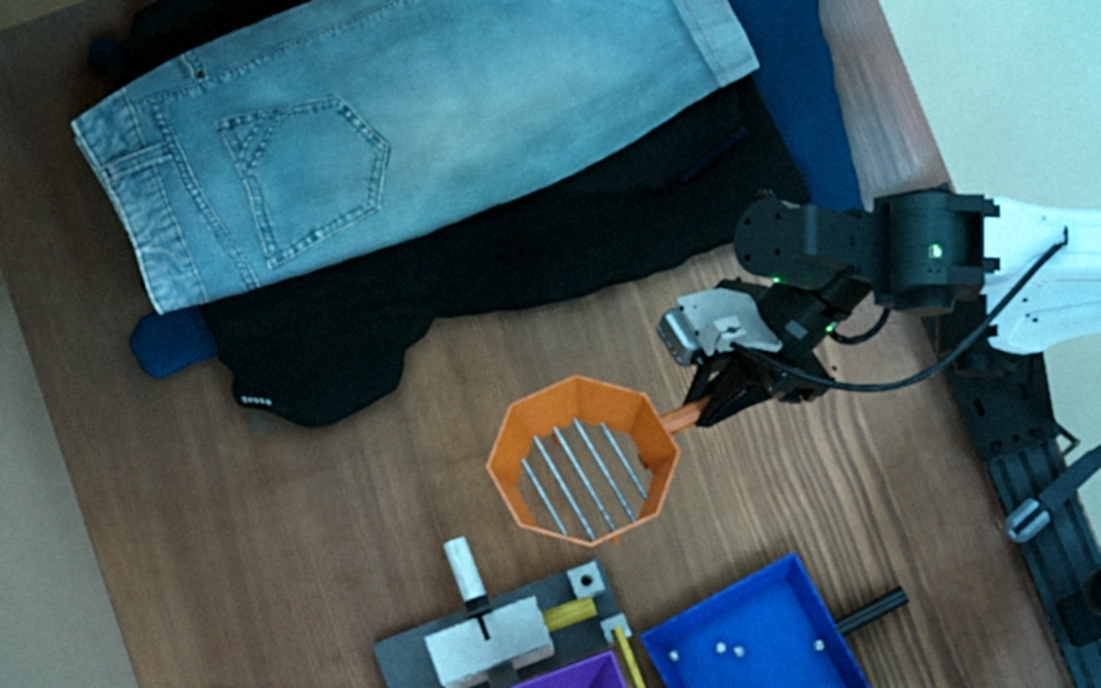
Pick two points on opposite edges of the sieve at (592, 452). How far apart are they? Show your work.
True size: about 13.7 cm
Edge pixels: (501, 426), (672, 475)
Size in the image = sqrt((672 - 501)^2 + (475 - 426)^2) = 178 px
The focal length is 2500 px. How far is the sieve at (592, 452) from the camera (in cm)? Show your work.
Distance = focal length * true size / size in the image = 2500 * 13.7 / 178 = 192.4 cm
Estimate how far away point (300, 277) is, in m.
2.163
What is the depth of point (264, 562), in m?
2.150
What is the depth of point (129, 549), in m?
2.154
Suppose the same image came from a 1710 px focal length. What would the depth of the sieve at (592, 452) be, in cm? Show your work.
Distance = focal length * true size / size in the image = 1710 * 13.7 / 178 = 131.6 cm
